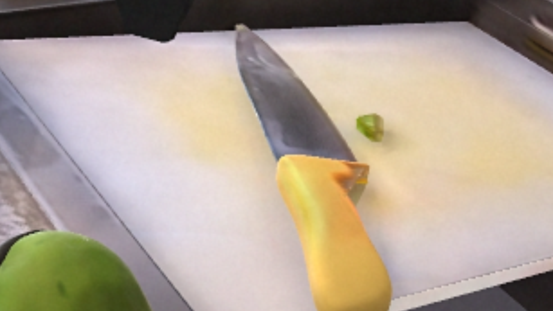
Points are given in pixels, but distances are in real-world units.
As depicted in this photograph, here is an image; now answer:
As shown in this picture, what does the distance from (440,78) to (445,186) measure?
145 millimetres

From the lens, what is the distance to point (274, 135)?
1.564ft

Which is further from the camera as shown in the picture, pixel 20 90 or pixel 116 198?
pixel 20 90

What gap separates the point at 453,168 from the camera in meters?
0.497

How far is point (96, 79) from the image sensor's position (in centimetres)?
51.0

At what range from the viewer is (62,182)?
405 millimetres

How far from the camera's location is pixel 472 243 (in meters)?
0.433

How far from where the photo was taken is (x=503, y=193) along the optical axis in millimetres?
483

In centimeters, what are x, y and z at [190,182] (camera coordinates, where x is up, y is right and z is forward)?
(-1.2, -3.9, 43.5)

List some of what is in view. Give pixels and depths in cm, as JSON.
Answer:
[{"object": "white cutting board", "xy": [465, 115], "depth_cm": 56.1}, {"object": "chef knife", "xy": [298, 132], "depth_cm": 48.7}]

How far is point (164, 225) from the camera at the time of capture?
0.401 m

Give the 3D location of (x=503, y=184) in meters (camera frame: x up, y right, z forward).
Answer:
(-0.015, 0.118, 0.492)

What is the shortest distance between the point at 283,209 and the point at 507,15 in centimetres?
32.6

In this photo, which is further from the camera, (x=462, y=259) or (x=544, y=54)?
(x=544, y=54)

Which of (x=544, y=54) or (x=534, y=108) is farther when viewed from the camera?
(x=544, y=54)

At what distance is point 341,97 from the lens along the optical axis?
550mm

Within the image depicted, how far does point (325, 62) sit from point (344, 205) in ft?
0.678

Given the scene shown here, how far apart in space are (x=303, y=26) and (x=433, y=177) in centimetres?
20.4
